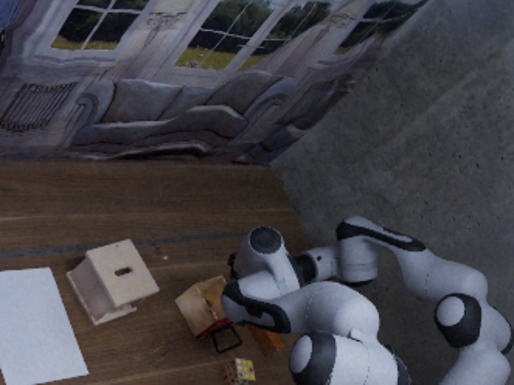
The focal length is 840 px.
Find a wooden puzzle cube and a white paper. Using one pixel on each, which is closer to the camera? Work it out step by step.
Wooden puzzle cube: at (236, 373), depth: about 212.4 cm
White paper: at (34, 320), depth: about 192.8 cm
Depths: 192.8 < 212.4
Answer: white paper
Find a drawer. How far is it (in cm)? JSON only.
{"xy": [207, 314], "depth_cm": 214.4}
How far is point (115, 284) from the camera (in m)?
1.97
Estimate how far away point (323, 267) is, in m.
2.23
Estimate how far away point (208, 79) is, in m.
2.13
